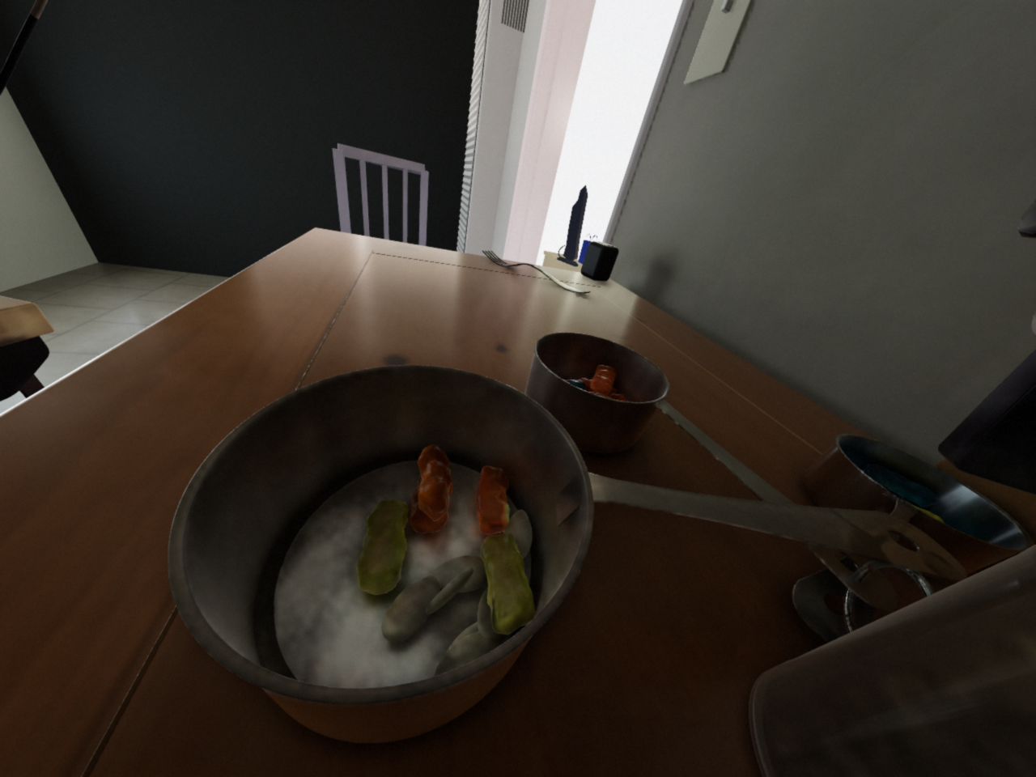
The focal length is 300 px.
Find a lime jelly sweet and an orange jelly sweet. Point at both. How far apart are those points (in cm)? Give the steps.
Lime jelly sweet: at (389, 530), depth ≈ 8.9 cm
Orange jelly sweet: at (441, 482), depth ≈ 9.6 cm
Offset across the image ≈ 1.8 cm
Depth offset = 9.6 − 8.9 = 0.7 cm
Straight-line distance = √(offset across the image² + depth offset²) = √(1.8² + 0.7²) = 1.9 cm
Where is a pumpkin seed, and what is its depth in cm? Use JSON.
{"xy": [423, 591], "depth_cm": 8.2}
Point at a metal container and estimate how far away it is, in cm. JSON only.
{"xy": [602, 432], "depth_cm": 14.0}
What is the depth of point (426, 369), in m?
0.104
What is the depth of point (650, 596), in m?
0.099
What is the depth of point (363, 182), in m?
1.431
